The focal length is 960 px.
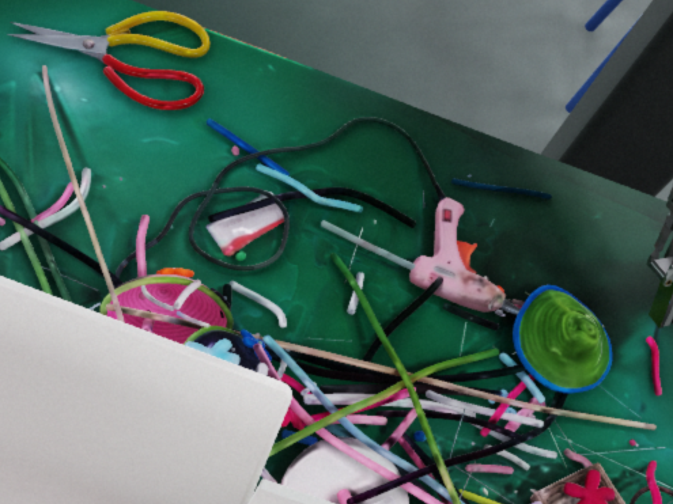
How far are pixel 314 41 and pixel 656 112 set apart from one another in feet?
2.947

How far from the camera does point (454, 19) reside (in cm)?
216.2

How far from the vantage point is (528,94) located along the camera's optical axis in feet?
6.929

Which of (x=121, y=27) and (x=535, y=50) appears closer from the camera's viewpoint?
(x=121, y=27)

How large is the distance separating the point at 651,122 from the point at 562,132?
0.840 feet

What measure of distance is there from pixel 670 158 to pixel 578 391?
1.876 ft

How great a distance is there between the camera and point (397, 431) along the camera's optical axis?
89.7 cm

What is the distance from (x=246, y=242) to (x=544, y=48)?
4.602 feet

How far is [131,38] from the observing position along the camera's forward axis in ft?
3.431

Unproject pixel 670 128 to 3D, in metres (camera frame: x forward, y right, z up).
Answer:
(1.353, 0.471, 0.172)

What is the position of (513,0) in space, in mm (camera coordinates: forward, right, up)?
(2224, 402, 564)

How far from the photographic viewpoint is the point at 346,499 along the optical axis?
33.09 inches

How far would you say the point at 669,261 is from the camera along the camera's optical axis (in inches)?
34.95

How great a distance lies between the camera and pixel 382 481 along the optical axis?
2.834ft

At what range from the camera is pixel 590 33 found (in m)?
2.230

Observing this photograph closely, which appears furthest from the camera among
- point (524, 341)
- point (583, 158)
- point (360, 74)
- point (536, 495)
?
point (360, 74)
